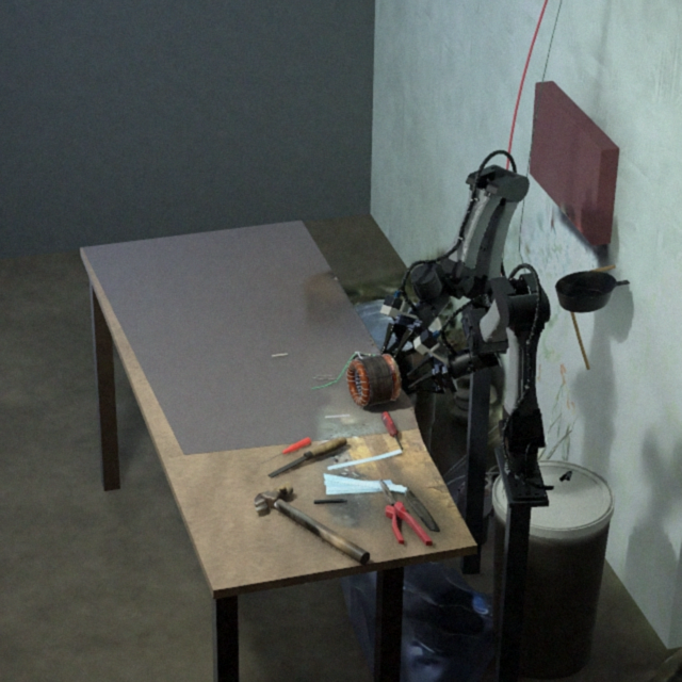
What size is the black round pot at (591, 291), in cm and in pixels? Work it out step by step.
Actual size ≈ 14.9 cm
Edge pixels: (557, 296), (616, 286)
Size in the image = √((616 - 557)² + (296 - 286)²) = 60 px
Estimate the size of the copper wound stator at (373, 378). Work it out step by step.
Actual size ≈ 11.6 cm
Edge pixels: (368, 353), (378, 403)
Size in the image = √((378 - 368)² + (403 - 353)²) = 51 px
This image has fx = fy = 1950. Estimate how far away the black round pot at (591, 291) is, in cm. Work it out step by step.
Depth = focal length × actual size / size in the image = 1950 × 14.9 / 60 = 484.2 cm
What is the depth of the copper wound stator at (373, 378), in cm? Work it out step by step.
Depth = focal length × actual size / size in the image = 1950 × 11.6 / 51 = 443.5 cm
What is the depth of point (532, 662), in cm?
466.7
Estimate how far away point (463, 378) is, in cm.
567.2
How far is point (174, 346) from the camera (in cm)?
460.3
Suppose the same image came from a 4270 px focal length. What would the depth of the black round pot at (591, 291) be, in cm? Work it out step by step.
Depth = focal length × actual size / size in the image = 4270 × 14.9 / 60 = 1060.4 cm
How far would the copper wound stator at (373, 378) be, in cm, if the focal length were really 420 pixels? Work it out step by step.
Depth = focal length × actual size / size in the image = 420 × 11.6 / 51 = 95.5 cm
